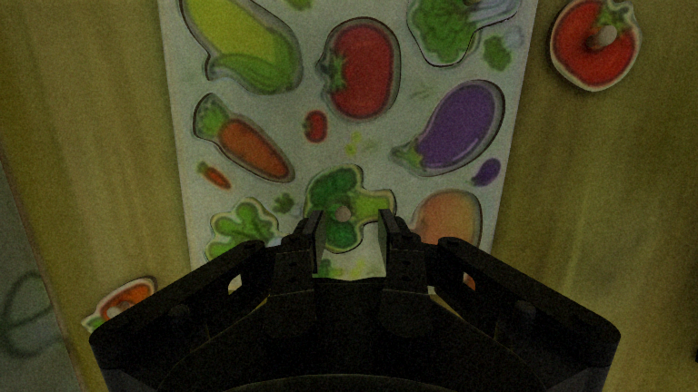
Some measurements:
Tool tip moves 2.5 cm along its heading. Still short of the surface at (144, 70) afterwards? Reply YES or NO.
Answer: YES
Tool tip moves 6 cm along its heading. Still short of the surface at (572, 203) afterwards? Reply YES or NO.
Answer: NO
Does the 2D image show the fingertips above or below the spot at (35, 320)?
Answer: In the 2D image, the fingertips are above the spot at (35, 320).
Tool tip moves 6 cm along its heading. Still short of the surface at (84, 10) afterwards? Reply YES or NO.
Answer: NO
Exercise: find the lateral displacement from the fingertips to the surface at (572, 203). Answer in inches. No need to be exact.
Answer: It comes to 6 in right.
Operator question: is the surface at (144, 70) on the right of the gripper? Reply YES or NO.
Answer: NO
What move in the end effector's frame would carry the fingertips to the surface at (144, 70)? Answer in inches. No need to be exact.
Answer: In the end effector's own frame, reaching the surface at (144, 70) takes a move of 5 in left, 4 in up and 1 in forward.
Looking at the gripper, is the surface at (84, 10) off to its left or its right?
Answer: Going by the photo, left.
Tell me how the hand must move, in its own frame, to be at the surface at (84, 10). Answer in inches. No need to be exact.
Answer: Move the gripper 6 in left, 5 in up and 1 in forward.
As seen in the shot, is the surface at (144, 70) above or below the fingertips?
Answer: In the shot, the surface at (144, 70) is above the fingertips.
